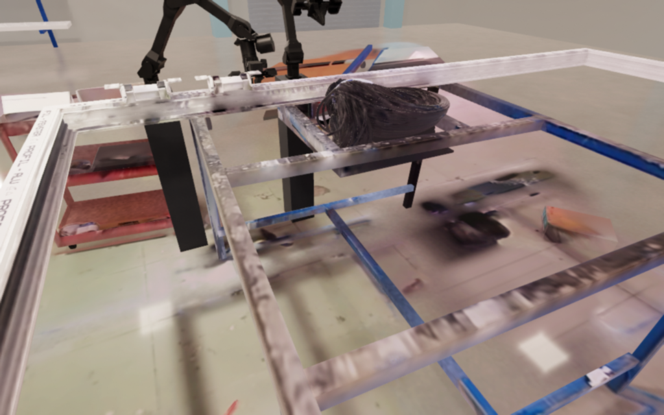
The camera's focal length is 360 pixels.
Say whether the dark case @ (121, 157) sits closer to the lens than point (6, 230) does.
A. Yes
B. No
B
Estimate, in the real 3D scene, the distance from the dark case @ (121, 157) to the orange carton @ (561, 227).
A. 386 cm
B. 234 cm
B
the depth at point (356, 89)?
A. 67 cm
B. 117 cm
B
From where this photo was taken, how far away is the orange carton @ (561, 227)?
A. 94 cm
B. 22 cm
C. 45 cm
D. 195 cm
D
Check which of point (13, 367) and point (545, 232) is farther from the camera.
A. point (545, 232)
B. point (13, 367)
A
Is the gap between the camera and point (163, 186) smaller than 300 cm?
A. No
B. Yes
B
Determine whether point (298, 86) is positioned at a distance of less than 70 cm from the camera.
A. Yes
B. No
B
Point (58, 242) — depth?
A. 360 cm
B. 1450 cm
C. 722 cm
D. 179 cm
D
